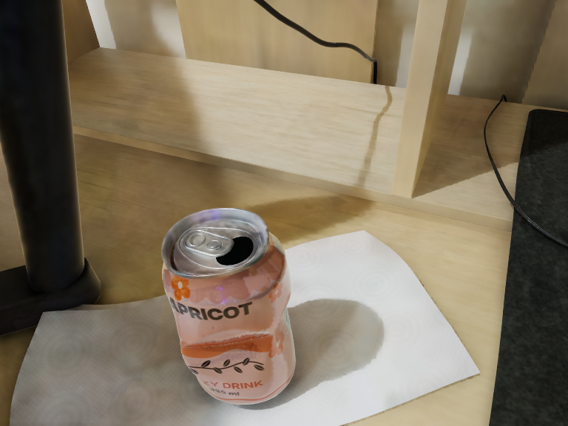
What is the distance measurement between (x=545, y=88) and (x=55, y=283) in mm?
556

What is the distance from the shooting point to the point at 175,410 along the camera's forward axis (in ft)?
0.895

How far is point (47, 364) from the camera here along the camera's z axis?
0.298 meters

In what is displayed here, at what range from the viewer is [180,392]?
0.929 feet

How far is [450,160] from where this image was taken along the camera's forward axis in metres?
0.452

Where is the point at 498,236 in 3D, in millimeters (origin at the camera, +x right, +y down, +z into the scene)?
(187, 20, 381)

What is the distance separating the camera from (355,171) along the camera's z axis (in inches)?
17.43

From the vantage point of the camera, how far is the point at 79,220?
1.004 feet

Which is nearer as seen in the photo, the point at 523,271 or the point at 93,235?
the point at 523,271

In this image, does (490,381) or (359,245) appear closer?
(490,381)

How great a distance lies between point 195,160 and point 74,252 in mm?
209

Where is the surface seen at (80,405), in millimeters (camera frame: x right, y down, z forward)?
(-130, 123, 278)

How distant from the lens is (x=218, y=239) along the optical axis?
223 mm

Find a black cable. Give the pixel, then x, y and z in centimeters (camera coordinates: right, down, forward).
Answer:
[321,41], at (3.6, -16.5, 42.0)

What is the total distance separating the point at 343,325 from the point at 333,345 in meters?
0.019

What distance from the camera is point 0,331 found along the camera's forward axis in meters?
0.318

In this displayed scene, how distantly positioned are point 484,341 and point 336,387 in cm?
11.1

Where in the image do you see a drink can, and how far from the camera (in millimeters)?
(222, 257), 213 millimeters

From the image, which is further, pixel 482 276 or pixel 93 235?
pixel 93 235
